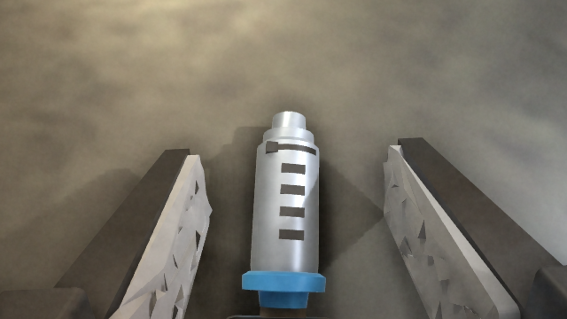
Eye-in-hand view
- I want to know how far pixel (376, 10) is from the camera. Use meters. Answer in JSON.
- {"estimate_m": 0.094}
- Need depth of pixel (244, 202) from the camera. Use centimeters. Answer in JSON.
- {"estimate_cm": 8.3}
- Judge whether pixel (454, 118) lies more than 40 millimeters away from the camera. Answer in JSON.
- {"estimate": true}
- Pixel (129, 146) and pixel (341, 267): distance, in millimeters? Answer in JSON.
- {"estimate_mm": 53}
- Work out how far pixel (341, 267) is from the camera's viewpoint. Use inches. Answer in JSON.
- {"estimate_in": 3.1}
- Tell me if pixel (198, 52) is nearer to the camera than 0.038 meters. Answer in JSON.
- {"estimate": false}
